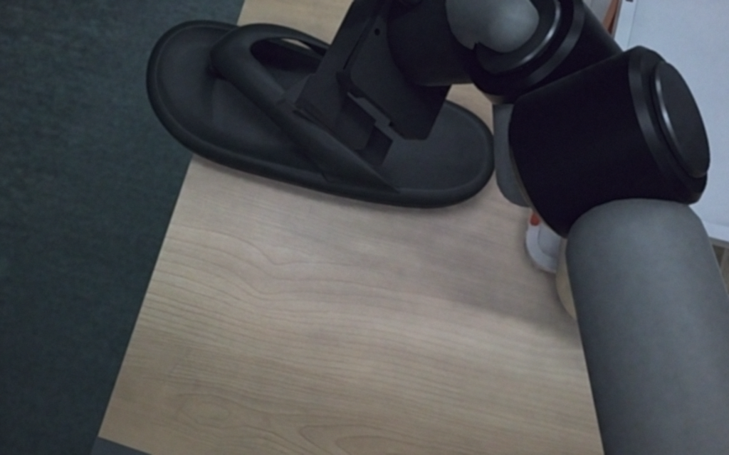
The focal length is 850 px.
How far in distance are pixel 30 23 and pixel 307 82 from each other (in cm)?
110.1

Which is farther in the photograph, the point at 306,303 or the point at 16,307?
the point at 16,307

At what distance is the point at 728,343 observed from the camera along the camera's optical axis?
0.298 metres

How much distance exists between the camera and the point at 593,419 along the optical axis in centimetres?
64.1

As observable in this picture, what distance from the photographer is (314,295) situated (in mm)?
660

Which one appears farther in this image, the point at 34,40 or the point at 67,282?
the point at 34,40

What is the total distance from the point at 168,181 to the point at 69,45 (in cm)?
28.8

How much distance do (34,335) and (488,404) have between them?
85.5cm

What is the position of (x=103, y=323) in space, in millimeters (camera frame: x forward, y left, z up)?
(1274, 389, -144)

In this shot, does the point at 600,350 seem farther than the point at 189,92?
No

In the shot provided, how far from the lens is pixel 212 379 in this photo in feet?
2.105

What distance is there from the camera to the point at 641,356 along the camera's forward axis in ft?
0.977

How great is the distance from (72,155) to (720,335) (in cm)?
120.3

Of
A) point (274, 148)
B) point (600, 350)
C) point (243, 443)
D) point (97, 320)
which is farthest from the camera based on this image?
point (97, 320)

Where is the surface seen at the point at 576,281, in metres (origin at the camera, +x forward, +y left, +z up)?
(0.323, -0.080, -0.020)

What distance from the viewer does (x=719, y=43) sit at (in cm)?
53.3

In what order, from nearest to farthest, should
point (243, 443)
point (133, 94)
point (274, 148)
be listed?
1. point (243, 443)
2. point (274, 148)
3. point (133, 94)

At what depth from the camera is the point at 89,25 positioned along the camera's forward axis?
1396 mm

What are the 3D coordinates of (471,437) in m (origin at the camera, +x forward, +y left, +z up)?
(0.636, -0.080, -0.157)

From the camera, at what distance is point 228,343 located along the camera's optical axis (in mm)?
649

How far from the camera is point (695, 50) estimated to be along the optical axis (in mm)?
532

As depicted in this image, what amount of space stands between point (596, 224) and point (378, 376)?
1.171 feet

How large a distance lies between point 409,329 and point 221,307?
0.146 meters
